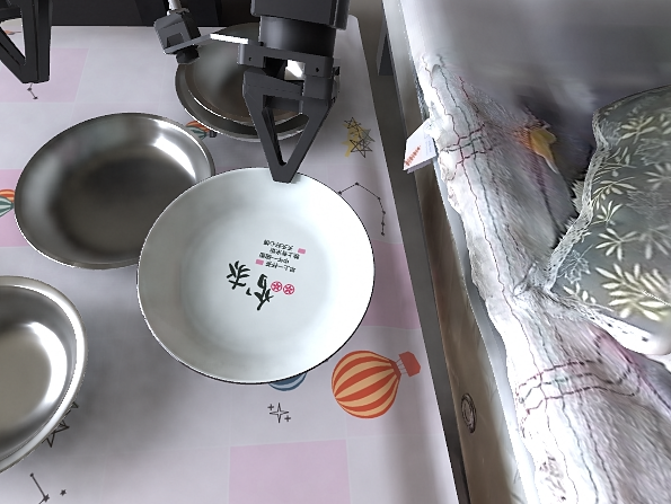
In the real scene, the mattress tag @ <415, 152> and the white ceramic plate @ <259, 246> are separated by 24 cm, point to point.
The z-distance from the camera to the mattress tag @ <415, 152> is 54 cm.
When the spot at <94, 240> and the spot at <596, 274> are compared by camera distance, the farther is the spot at <94, 240>.
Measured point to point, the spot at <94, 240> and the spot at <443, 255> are 41 cm apart.
